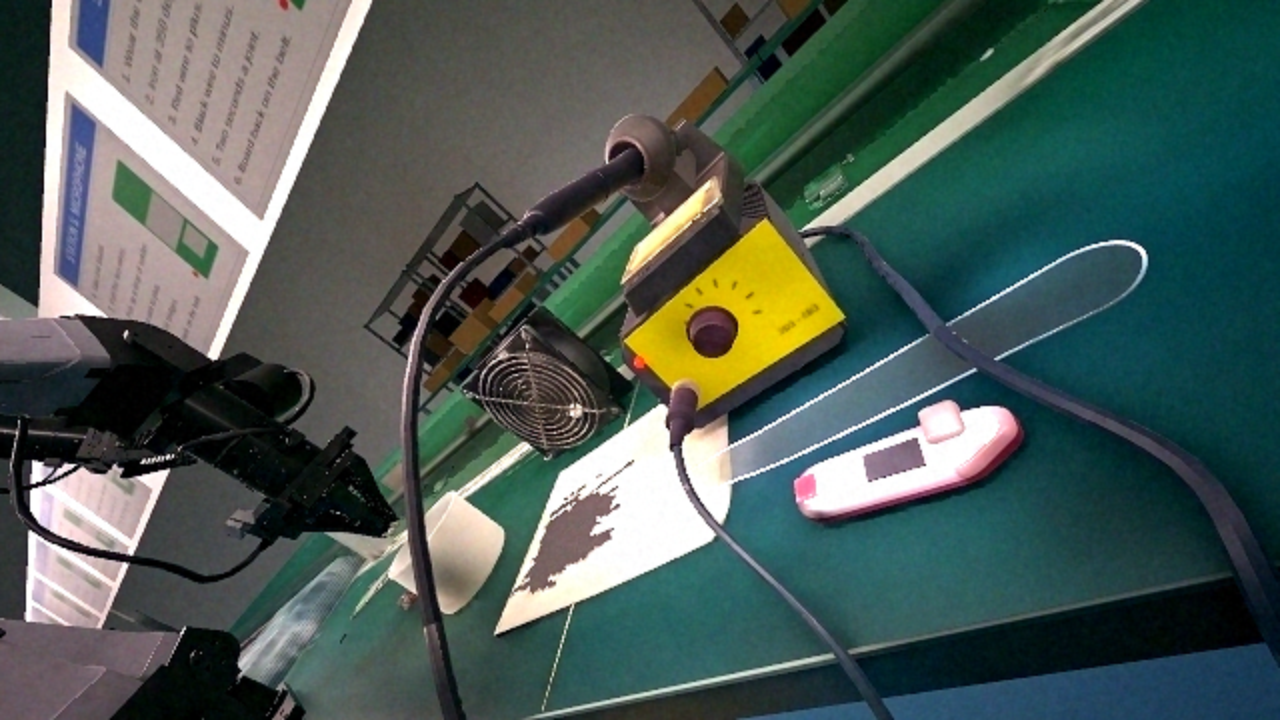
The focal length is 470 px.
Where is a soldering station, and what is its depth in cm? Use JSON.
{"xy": [745, 311], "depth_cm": 25.9}
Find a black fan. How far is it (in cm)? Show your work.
Position in the image: (505, 389)
Opposite edges: (498, 345), (596, 431)
Apparent span = √((596 − 498)² + (431 − 345)²) = 130 px
Actual span ≈ 12.6 cm
Distance from the camera = focal length × actual span / apparent span = 470 × 12.6 / 130 = 45.6 cm
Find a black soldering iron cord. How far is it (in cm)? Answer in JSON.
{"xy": [415, 375], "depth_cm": 14.3}
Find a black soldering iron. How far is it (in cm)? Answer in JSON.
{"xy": [591, 197], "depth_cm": 23.9}
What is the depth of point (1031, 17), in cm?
42.3
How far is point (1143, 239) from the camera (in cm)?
17.4
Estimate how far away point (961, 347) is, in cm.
18.4
